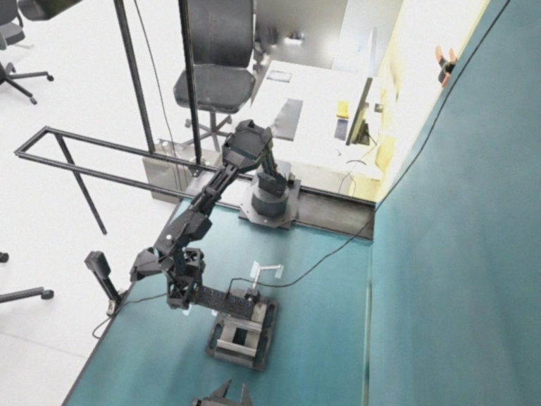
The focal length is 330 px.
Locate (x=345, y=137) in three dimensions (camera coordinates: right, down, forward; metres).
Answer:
(0.358, -0.314, 1.570)

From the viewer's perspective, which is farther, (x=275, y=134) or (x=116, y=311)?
(x=275, y=134)

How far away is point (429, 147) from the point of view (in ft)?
2.94

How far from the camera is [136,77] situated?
1078mm

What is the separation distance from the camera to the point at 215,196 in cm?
74.1

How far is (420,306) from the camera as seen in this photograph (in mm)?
736

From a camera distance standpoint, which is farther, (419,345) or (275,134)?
(275,134)

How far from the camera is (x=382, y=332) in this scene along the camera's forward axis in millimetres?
885

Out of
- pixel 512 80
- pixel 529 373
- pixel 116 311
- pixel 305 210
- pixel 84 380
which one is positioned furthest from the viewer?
pixel 305 210

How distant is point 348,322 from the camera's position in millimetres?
956

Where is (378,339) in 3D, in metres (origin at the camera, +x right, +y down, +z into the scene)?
(0.293, 0.369, 0.890)

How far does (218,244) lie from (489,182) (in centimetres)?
77.4

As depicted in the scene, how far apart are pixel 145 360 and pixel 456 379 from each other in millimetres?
702

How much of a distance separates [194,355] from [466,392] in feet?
2.04

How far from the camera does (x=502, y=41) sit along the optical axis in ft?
2.09

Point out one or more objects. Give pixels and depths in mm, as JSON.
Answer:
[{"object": "black usb hub", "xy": [238, 309], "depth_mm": 861}, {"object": "keyboard", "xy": [286, 122], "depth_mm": 1586}, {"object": "bench vise", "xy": [254, 328], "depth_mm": 864}, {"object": "monitor", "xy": [356, 121], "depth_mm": 1370}]

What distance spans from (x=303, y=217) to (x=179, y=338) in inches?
22.81

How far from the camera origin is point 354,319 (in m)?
0.96
